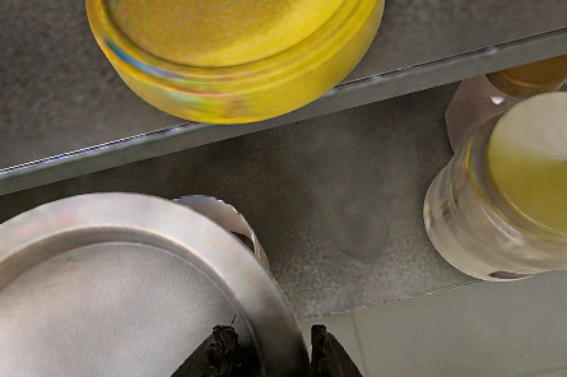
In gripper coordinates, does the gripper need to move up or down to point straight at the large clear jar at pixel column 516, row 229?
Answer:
You'd move down.
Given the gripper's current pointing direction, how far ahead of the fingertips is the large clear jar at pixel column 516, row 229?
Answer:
I'd say 18.4 centimeters.
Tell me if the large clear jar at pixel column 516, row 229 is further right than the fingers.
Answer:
Yes.
